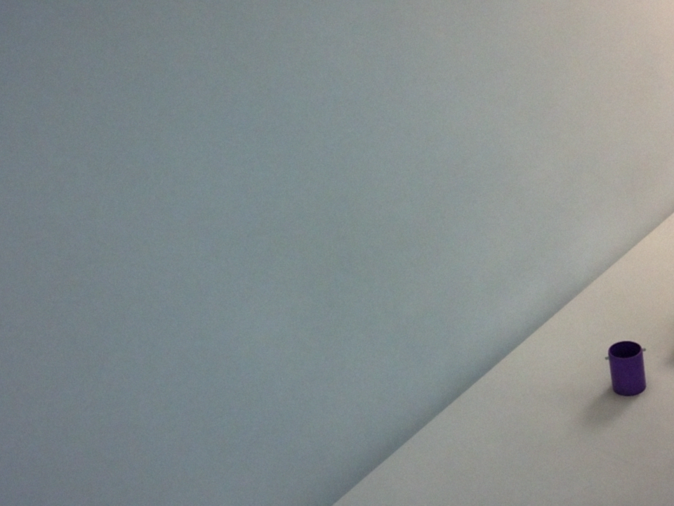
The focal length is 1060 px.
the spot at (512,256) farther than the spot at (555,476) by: 0.25 m
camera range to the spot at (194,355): 1.27 m
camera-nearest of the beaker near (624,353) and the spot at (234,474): the spot at (234,474)
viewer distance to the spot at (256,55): 1.25 m
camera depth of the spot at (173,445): 1.27 m
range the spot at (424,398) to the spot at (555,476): 0.24 m
